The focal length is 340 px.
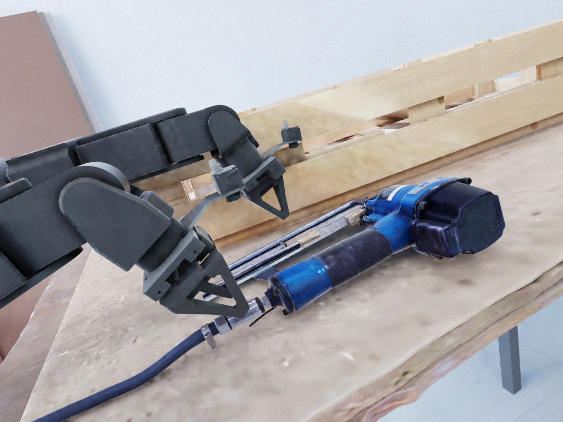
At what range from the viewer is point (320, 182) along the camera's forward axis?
67.6cm

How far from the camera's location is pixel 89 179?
267mm

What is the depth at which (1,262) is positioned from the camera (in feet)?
0.825

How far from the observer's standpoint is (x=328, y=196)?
68.8 centimetres

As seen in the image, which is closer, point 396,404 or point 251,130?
point 396,404

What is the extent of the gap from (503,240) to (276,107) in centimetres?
41.2

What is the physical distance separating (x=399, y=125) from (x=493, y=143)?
26.03 inches

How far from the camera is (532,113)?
78.5 centimetres

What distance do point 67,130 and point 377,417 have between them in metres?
2.082

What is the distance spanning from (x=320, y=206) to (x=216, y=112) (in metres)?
0.317

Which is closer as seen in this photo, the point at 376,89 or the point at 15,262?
the point at 15,262

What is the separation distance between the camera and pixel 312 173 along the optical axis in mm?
666

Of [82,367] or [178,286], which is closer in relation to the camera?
[178,286]

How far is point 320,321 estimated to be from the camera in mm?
376

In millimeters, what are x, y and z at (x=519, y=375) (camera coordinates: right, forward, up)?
(769, 1089, -531)

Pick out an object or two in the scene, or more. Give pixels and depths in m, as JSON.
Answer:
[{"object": "blue nail gun", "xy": [461, 228], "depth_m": 0.364}]

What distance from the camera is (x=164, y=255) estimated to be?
30.6 cm

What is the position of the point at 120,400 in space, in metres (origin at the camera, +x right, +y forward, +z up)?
(-0.165, 0.346, -0.195)
